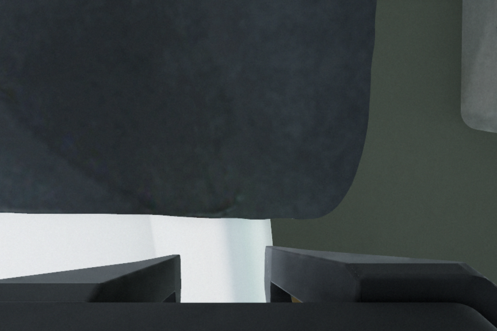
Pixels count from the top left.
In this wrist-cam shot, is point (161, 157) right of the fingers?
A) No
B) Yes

A) No

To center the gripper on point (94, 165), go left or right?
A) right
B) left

B) left

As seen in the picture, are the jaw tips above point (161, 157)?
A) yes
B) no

B) no

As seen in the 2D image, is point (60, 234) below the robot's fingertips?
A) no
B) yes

A) no

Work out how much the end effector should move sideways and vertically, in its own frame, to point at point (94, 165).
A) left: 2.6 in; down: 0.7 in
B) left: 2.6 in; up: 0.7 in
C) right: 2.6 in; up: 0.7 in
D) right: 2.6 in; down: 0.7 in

B) left: 2.6 in; up: 0.7 in

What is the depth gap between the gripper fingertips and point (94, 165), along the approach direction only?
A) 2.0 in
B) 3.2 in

B) 3.2 in

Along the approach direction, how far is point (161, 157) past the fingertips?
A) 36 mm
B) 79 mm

B) 79 mm

